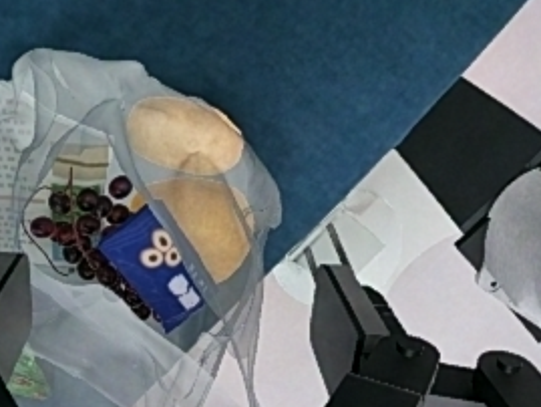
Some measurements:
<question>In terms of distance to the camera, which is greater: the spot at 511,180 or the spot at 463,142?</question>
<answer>Out of the spot at 511,180 and the spot at 463,142, the one further from the camera is the spot at 463,142.</answer>
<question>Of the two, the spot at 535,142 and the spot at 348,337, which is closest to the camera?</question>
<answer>Measured from the camera, the closer of the spot at 535,142 and the spot at 348,337 is the spot at 348,337.</answer>
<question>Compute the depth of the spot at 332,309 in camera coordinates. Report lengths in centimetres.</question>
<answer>The camera is separated from the spot at 332,309 by 13.6 cm.</answer>
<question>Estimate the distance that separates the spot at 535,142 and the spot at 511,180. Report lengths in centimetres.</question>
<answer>The direct distance between the spot at 535,142 and the spot at 511,180 works out to 5.2 cm.</answer>
